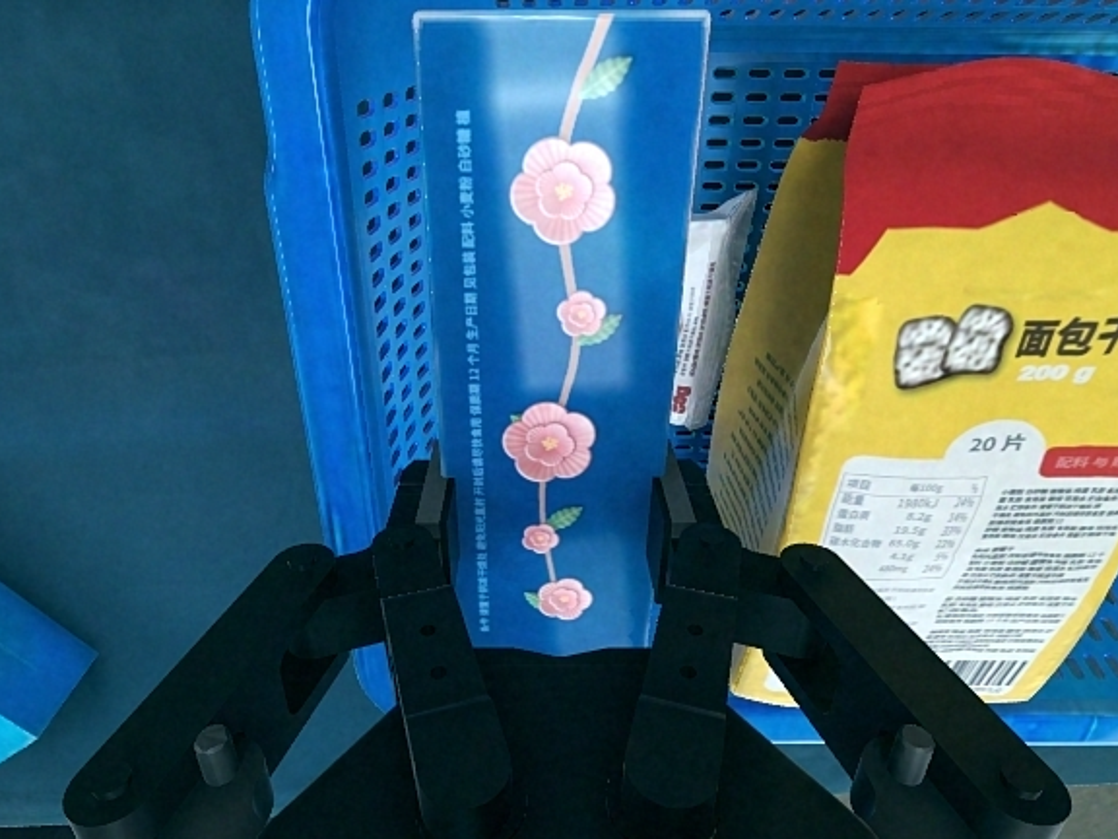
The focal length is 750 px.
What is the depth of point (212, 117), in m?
0.27
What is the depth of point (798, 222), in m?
0.20
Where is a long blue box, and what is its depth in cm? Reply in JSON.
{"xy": [567, 134], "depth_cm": 13.3}
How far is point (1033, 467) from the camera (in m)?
0.19
